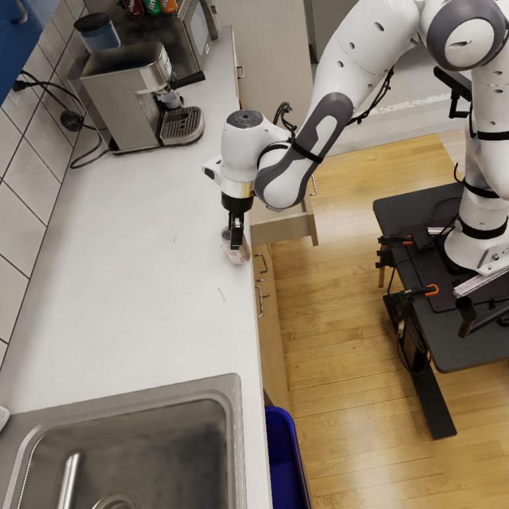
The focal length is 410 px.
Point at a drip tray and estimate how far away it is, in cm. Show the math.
Pixel: (191, 126)
Endpoints: (161, 130), (205, 123)
Apparent size = √((205 - 161)² + (130 - 123)²) = 45 px
Actual size ≈ 15.6 cm
Distance = focal length · actual size / apparent size = 410 · 15.6 / 45 = 142.1 cm
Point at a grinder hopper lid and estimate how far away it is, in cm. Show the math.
Pixel: (102, 20)
Endpoints: (74, 27), (109, 17)
Apparent size = √((109 - 74)² + (27 - 17)²) = 36 px
Actual size ≈ 11.8 cm
Distance = focal length · actual size / apparent size = 410 · 11.8 / 36 = 134.4 cm
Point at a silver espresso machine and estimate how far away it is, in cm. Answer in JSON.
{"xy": [118, 71], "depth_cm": 123.8}
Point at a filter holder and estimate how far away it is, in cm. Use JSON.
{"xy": [165, 91], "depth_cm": 134.4}
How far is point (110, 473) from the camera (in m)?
0.946
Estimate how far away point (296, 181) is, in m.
0.765
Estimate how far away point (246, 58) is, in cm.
217.9
